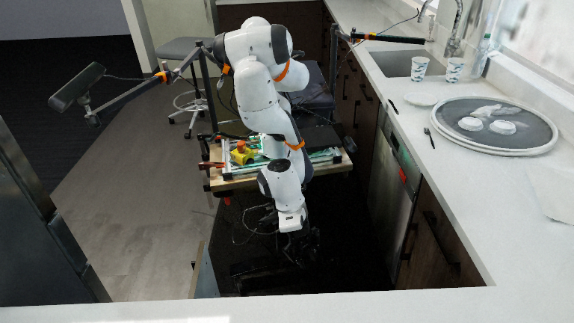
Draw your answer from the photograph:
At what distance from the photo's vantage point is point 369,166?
203.9 centimetres

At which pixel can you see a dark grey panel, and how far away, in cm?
[56, 222], 102.0 cm

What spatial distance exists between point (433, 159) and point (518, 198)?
285 mm

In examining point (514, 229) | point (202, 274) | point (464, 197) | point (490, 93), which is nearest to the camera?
point (514, 229)

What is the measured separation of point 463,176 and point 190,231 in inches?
64.24

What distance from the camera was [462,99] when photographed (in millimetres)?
1536

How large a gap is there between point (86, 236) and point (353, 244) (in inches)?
66.43

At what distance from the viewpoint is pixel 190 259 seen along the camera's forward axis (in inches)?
77.07

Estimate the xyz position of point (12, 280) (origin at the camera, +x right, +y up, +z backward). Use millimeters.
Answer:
(-707, -305, -857)

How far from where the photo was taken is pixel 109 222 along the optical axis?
222.9cm

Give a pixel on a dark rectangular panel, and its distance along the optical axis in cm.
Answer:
[31,181], 92.9 cm

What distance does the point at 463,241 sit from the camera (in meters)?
0.94

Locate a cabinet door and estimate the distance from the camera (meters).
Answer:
(415,254), 1.338 meters

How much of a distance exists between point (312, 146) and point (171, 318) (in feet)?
2.93

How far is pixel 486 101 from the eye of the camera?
1.51m

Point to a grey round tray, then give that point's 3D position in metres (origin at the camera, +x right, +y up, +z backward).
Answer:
(534,140), at (0.924, 0.077, -1.242)

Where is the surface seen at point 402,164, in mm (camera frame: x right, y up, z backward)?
(494, -14, -1423)

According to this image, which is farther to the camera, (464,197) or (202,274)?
(202,274)

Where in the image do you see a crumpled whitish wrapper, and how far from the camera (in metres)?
(480,111), 1.414 metres

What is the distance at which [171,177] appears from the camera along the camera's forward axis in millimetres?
2601

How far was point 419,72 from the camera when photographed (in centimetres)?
173.7

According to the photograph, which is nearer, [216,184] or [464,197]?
[464,197]

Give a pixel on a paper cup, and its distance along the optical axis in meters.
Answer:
[454,72], 1.706 meters
